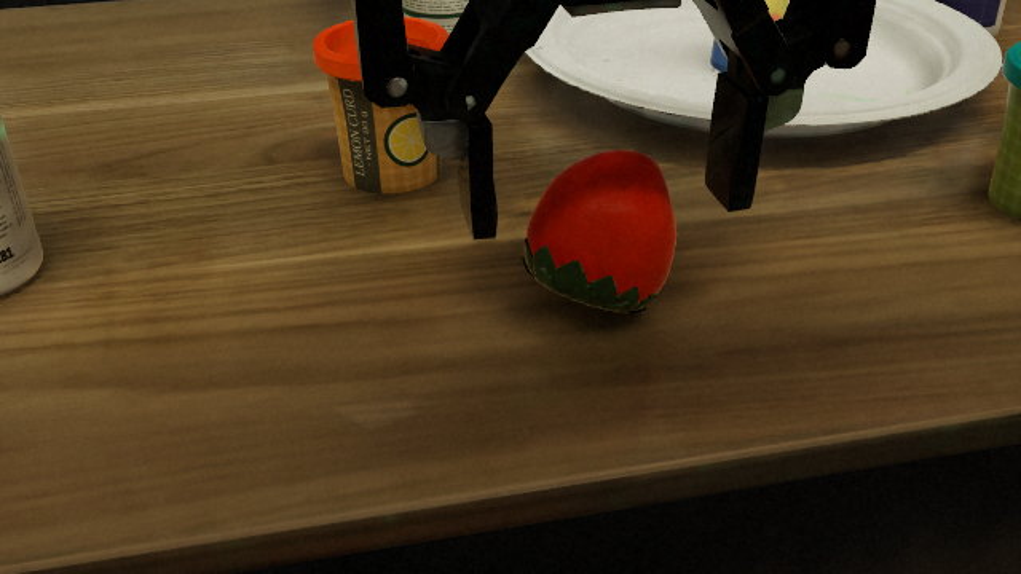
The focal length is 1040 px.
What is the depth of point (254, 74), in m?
0.508
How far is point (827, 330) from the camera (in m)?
0.320
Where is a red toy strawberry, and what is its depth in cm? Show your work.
Pixel: (621, 260)
Edge pixels: (584, 304), (623, 150)
Size in pixels = sqrt((623 - 584)^2 + (304 - 150)^2) = 159 px
True size: about 4.8 cm
Distance from the camera = focal length * true size / size in pixels = 1040 * 4.8 / 159 = 31.4 cm
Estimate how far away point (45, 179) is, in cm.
41.5
